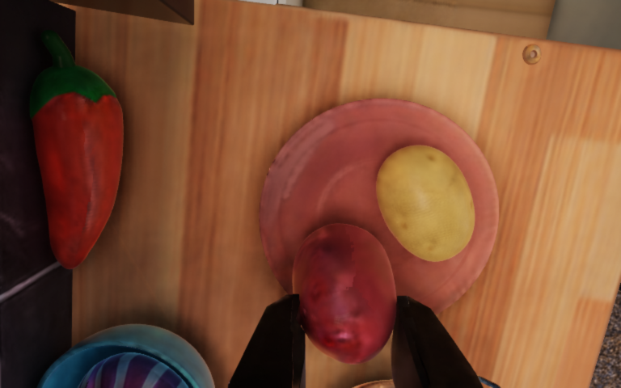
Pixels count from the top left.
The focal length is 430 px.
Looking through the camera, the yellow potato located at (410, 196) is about 149 mm away.
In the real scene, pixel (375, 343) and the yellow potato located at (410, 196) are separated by 53 mm, point to point.
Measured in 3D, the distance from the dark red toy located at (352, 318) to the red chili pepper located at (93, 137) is 109 mm.
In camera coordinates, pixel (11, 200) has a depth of 145 mm.
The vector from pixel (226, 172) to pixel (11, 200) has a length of 76 mm.
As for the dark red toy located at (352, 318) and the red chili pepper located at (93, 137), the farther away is the red chili pepper.
